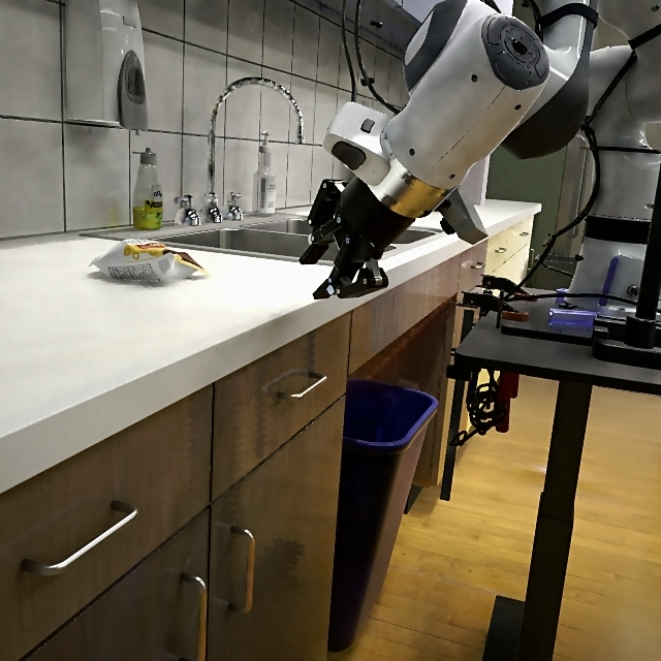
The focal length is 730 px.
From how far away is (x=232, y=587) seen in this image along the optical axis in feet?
2.855

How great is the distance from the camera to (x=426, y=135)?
623 mm

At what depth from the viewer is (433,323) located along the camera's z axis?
2.042 meters

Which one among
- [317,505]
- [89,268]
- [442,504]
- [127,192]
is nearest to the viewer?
[89,268]

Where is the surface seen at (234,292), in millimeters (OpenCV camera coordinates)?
(-121, -48, 923)

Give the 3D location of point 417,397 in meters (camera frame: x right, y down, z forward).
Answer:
(0.207, 0.158, 1.728)

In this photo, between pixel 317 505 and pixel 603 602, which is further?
pixel 603 602

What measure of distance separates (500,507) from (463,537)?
0.824 feet

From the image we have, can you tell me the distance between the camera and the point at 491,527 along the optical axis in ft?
7.042

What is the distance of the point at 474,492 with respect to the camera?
2368mm

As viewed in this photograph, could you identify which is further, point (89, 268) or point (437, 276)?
point (437, 276)

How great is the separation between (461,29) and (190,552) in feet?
1.864

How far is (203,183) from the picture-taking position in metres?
1.818

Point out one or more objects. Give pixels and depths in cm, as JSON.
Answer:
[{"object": "dispenser", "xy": [129, 82], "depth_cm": 132.1}, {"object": "pump soap bottle", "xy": [266, 196], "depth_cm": 192.8}, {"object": "faucet spout", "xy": [210, 134], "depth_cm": 166.7}, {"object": "snack bag", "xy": [159, 268], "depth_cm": 93.0}, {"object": "dish soap bottle", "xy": [144, 202], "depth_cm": 145.0}]

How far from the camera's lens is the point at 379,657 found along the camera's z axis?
1557mm

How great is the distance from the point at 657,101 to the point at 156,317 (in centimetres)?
74.9

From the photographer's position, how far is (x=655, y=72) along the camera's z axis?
992 millimetres

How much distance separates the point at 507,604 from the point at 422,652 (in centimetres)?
22.0
